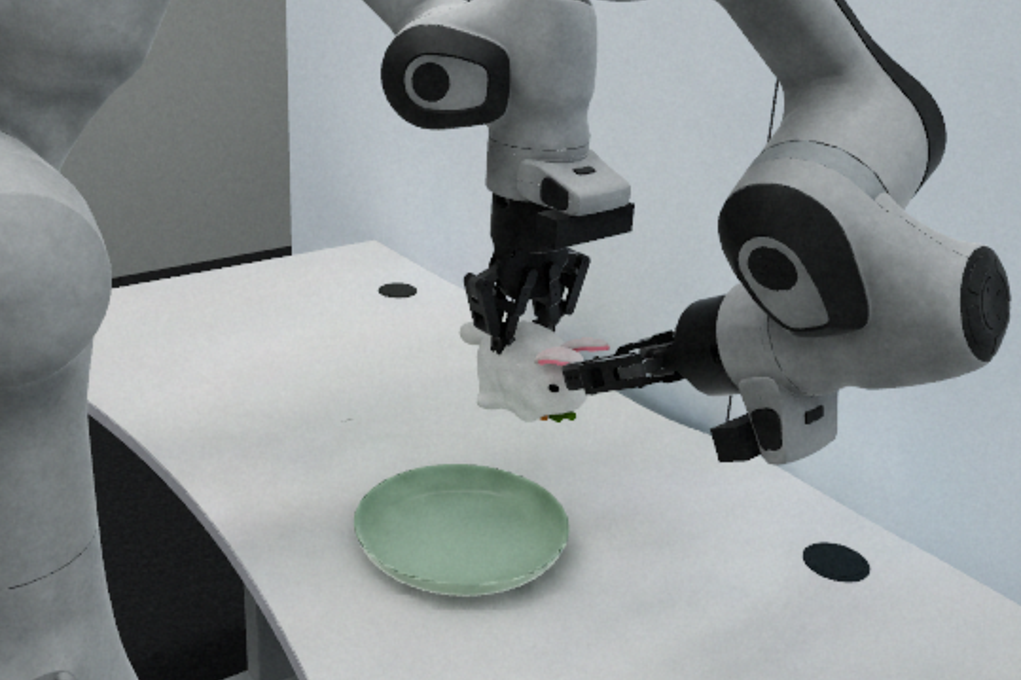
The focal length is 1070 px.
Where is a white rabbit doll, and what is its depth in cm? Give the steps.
Position in the image: (519, 370)
Edges: (515, 416), (538, 324)
Apparent size = √((538 - 515)² + (416 - 324)²) = 95 px
True size ≈ 8.8 cm
Depth = focal length × true size / apparent size = 1070 × 8.8 / 95 = 99.1 cm
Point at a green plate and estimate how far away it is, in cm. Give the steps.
Position in the image: (491, 548)
Edges: (354, 530), (570, 530)
Apparent size = 570 - 354 = 216 px
True size ≈ 20.2 cm
Depth = focal length × true size / apparent size = 1070 × 20.2 / 216 = 100.1 cm
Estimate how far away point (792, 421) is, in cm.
74.0
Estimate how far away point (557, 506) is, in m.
1.037
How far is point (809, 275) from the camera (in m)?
0.634
